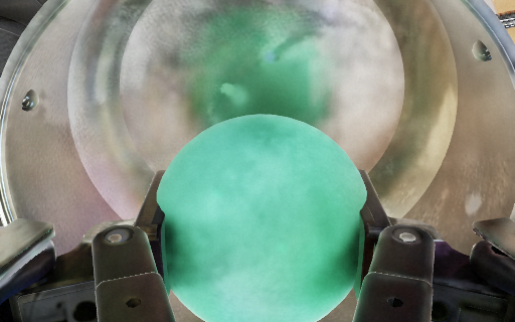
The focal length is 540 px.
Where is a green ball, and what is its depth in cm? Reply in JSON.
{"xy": [299, 259], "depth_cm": 12.1}
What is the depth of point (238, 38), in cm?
16.9
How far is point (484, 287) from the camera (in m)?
0.108
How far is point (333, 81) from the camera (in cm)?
17.6
